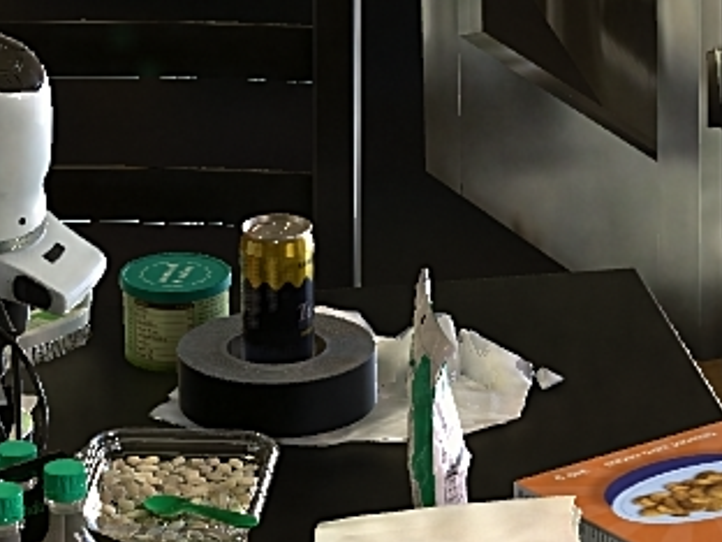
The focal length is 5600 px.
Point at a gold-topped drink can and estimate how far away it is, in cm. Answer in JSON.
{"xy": [264, 297], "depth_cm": 434.7}
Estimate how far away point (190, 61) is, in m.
4.948
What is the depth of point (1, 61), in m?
3.947
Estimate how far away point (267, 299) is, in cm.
434.7
